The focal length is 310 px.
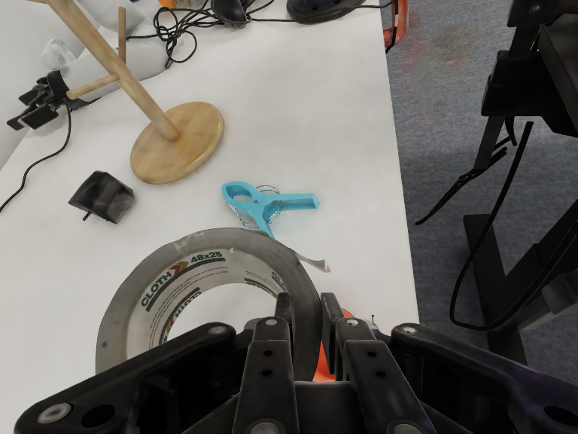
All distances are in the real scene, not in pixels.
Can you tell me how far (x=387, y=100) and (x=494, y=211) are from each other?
233 millimetres

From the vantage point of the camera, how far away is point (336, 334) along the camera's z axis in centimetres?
10.8

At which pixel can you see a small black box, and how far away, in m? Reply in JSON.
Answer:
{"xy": [106, 191], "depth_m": 0.410}

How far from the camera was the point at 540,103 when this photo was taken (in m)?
0.352

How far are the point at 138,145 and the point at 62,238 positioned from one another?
0.587ft

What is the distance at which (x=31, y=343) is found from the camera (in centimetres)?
37.9

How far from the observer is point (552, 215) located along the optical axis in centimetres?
96.0

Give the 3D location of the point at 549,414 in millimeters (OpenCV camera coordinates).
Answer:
(54, 41, 64)

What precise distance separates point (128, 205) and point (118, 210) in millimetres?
16

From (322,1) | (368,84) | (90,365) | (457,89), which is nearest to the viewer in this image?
(90,365)

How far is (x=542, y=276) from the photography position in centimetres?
36.0

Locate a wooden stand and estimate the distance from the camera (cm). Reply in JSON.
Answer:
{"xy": [190, 148], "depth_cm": 45.5}

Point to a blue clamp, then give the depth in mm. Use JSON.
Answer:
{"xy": [243, 209], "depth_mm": 355}

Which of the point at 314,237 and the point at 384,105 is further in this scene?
the point at 384,105

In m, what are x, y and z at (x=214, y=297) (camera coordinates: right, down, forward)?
(-0.080, 0.086, 0.333)

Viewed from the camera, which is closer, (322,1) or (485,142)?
(485,142)

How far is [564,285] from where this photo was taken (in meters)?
0.243

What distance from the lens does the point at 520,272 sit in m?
0.587

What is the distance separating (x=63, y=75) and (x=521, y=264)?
94.7 cm

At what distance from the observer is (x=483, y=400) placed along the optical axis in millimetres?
87
